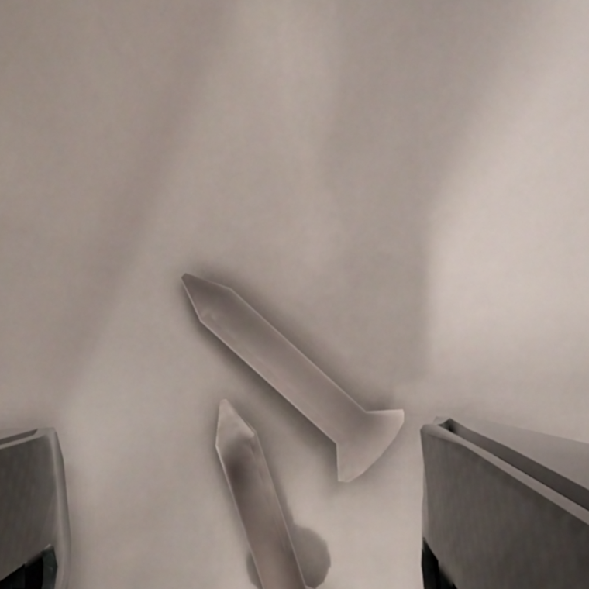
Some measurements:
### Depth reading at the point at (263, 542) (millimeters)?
About 92 millimeters

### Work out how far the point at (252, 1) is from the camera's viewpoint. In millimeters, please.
About 82 millimeters

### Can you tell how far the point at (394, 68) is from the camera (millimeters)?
About 83 millimeters

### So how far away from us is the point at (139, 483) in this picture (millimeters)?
About 97 millimeters

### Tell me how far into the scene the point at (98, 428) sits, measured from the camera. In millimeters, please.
About 95 millimeters

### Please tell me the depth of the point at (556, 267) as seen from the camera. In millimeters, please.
About 88 millimeters

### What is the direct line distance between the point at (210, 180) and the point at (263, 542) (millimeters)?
About 37 millimeters

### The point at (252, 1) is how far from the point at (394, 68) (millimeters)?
About 14 millimeters

